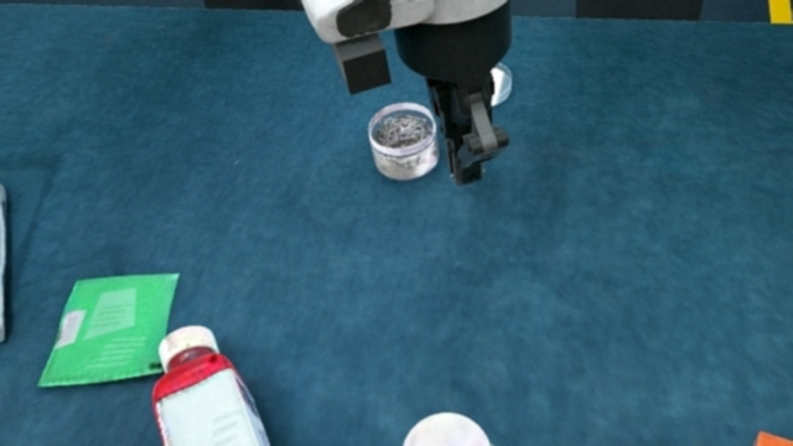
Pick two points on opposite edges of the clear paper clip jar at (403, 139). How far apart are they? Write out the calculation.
Actual size ≈ 7.0 cm
Edges: (398, 103), (409, 179)
Apparent size = √((409 − 398)² + (179 − 103)²) = 77 px
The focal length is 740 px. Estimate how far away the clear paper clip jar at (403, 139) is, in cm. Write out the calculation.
Distance from the camera = focal length × actual size / apparent size = 740 × 7.0 / 77 = 67.3 cm
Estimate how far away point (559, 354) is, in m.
0.526
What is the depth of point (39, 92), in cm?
81.0
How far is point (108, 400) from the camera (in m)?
0.555
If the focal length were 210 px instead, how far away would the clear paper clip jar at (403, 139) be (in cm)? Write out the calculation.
Distance from the camera = focal length × actual size / apparent size = 210 × 7.0 / 77 = 19.1 cm
